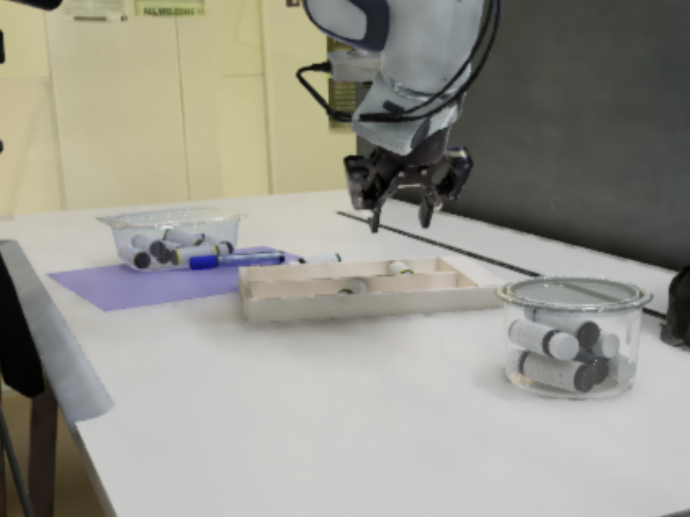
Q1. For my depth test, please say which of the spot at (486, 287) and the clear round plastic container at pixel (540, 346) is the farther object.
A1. The spot at (486, 287)

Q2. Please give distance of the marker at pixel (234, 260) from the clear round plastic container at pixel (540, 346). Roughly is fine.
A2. 63 cm

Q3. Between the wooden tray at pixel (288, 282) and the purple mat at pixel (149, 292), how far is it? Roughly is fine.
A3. 19 cm

